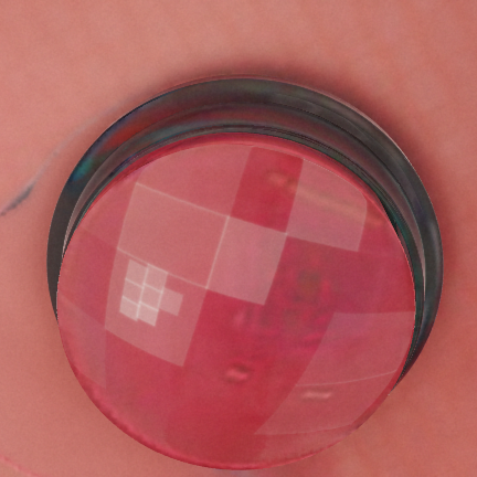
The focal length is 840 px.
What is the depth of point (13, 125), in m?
0.190
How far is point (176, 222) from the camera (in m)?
0.156
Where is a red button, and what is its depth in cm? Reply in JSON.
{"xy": [274, 295], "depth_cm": 15.6}
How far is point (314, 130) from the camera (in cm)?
16.4
